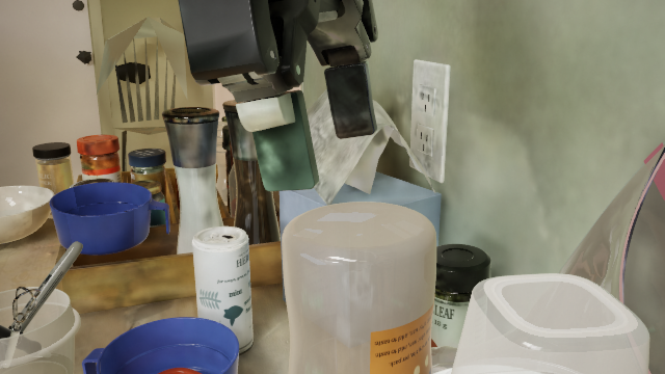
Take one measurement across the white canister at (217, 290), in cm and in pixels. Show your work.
Physical span ≈ 4.7 cm
Opposite edges: (196, 292), (250, 289)
Span in pixels = √((250 - 196)² + (292 - 289)²) = 54 px
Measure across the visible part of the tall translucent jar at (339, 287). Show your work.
Physical span ≈ 7.3 cm
Opposite edges: (284, 287), (435, 287)
Span in pixels = 435 - 284 = 151 px
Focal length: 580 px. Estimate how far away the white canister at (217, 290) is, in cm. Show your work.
Depth = focal length × physical span / span in pixels = 580 × 4.7 / 54 = 50.5 cm
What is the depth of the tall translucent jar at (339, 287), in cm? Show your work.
Depth = focal length × physical span / span in pixels = 580 × 7.3 / 151 = 28.0 cm
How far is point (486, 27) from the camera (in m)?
0.463
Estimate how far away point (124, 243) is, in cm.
61.7
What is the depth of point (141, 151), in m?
0.790
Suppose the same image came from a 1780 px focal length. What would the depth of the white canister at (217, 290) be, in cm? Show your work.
Depth = focal length × physical span / span in pixels = 1780 × 4.7 / 54 = 154.9 cm
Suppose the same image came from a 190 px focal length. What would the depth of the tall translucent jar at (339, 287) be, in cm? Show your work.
Depth = focal length × physical span / span in pixels = 190 × 7.3 / 151 = 9.2 cm
